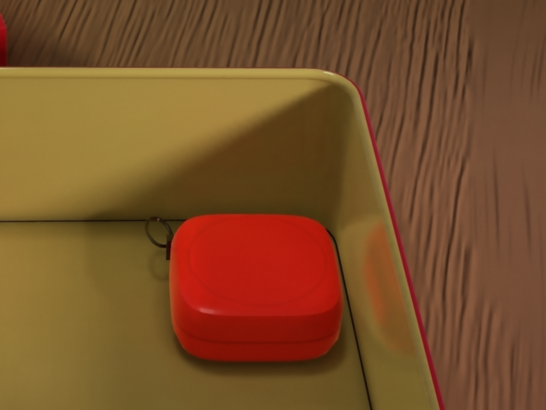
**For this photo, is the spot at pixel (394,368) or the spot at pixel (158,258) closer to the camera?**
spot at pixel (394,368)

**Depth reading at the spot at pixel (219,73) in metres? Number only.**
0.501

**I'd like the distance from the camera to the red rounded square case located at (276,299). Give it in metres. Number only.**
0.478

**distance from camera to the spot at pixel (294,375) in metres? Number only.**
0.484

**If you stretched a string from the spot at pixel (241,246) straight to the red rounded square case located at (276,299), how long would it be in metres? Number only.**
0.023

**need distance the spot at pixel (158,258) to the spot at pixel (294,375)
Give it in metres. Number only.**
0.060

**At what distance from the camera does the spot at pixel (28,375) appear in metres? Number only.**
0.476

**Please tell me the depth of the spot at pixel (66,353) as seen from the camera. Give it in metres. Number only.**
0.484

